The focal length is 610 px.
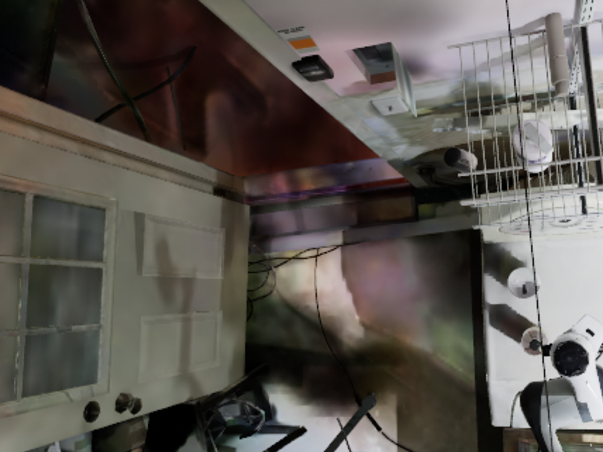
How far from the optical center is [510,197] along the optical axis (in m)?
1.075

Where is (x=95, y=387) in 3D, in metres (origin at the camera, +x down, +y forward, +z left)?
(0.489, 1.885, 0.612)

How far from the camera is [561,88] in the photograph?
1.029m

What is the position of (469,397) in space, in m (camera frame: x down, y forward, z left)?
(0.758, 2.570, -0.743)

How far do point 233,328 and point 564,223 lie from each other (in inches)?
62.33

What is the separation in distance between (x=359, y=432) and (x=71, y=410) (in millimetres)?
1380

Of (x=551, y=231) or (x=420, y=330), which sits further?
(x=420, y=330)

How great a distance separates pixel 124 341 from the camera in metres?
2.029

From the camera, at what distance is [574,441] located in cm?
174.0

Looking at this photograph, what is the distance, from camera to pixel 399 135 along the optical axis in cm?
178.1

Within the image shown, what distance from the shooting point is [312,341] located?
286.8cm

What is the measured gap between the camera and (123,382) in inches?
79.32

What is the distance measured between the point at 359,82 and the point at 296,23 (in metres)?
0.316

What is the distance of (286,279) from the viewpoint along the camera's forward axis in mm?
2949

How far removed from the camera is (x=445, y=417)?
2600mm

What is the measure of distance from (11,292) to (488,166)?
1.626 metres

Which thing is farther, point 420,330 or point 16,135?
point 420,330

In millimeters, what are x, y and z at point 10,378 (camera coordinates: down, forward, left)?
(390, 1623, 732)

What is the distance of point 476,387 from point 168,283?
1376mm

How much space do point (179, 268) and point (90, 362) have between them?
536 mm
